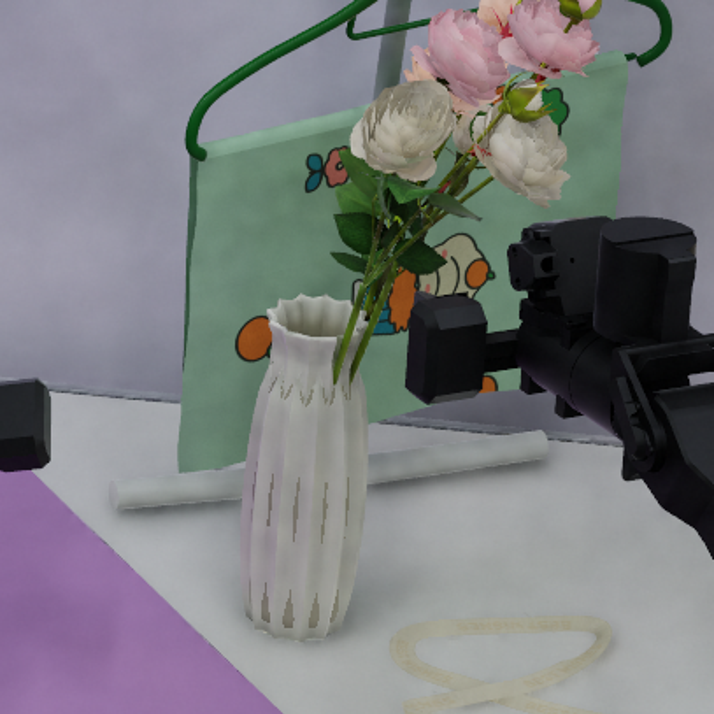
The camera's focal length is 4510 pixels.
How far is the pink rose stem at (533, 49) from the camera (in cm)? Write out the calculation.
Actual span ≈ 12.0 cm
Edges: (419, 63), (599, 42)
Span in the image = √((599 − 419)² + (63 − 42)²) = 181 px
Distance from the camera = focal length × actual span / span in the image = 4510 × 12.0 / 181 = 299.0 cm
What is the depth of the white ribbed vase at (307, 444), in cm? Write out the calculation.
Actual span ≈ 24.8 cm
Edges: (292, 640), (320, 296)
Span in the image = √((320 − 292)² + (640 − 296)²) = 345 px
Distance from the camera = focal length × actual span / span in the image = 4510 × 24.8 / 345 = 324.2 cm
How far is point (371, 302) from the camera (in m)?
3.13
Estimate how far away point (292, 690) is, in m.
3.16
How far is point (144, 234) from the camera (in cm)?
348.9
